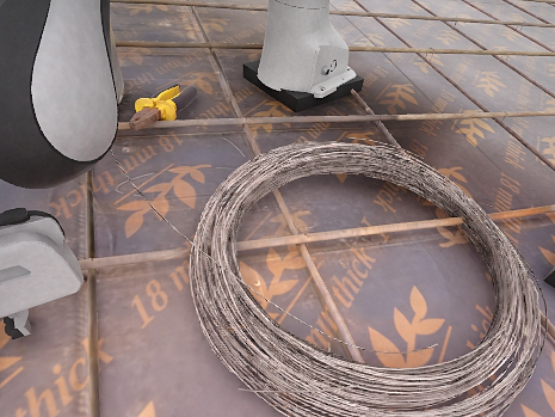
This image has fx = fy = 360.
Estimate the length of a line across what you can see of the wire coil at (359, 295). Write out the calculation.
Physical size ≈ 41.0 cm
Edge pixels: (193, 302), (540, 288)
Apparent size = √((540 - 193)² + (302 - 288)²) = 347 px
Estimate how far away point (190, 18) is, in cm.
93.6
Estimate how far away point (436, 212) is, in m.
0.570
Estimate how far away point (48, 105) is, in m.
0.185
